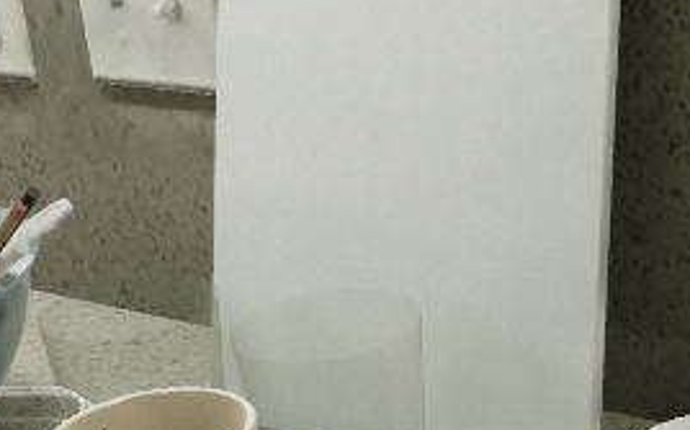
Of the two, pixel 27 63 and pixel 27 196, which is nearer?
pixel 27 196

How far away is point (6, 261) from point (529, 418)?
257 millimetres

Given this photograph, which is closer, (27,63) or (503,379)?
(503,379)

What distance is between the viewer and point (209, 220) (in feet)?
4.078

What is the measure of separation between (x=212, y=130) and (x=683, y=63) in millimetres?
331

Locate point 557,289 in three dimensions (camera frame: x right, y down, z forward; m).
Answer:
(0.098, 0.034, 0.977)

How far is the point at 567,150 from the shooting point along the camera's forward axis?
38.04 inches

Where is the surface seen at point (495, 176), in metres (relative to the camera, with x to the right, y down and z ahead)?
(0.070, -0.018, 0.996)

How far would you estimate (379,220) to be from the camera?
104.7cm

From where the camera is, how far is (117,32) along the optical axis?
1.234 metres

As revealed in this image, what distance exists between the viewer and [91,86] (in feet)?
4.186

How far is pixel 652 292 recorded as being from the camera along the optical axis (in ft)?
3.399

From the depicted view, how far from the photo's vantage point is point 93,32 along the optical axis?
1.249m

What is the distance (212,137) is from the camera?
47.93 inches

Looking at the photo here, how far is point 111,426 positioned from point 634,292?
0.275 m

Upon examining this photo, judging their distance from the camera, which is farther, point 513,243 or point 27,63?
point 27,63

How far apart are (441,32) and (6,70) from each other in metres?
0.400
